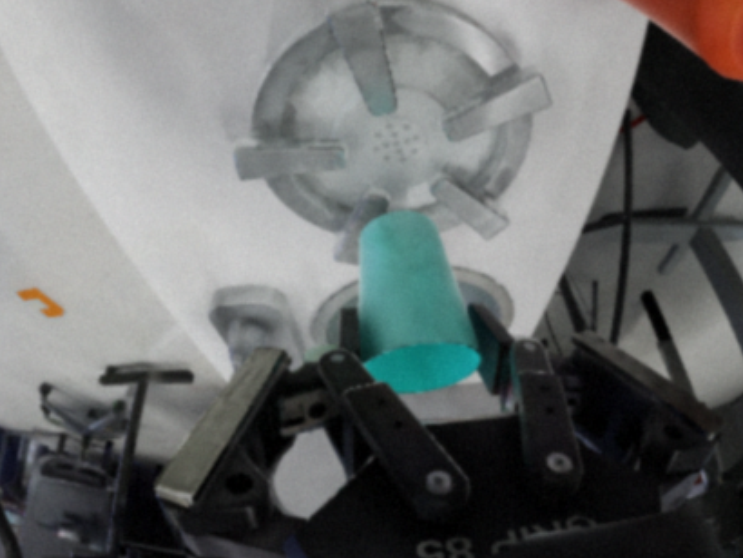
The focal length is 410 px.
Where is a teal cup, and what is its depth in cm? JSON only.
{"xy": [408, 267], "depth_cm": 15.3}
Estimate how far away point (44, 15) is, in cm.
11.8
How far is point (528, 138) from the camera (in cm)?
16.8
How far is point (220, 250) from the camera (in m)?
0.25
